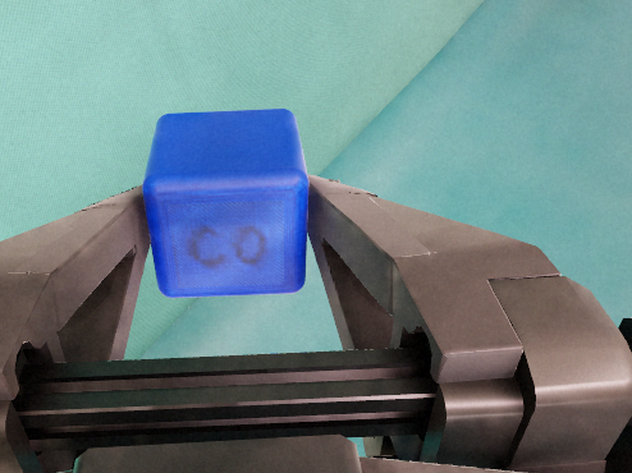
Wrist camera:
open gripper how much for the blue block (centimetres)? Just the number.
4.0
Depth reading at the blue block (centimetres)? Just the number.
14.1
